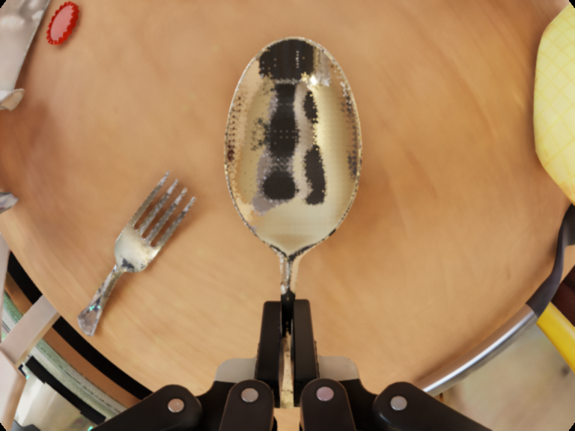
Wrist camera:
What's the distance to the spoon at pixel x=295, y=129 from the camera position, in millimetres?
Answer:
72 millimeters
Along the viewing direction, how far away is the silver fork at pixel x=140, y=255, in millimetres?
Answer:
128 millimeters
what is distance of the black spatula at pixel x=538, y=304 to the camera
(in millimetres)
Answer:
110 millimeters
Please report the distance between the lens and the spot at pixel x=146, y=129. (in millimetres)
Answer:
105 millimeters
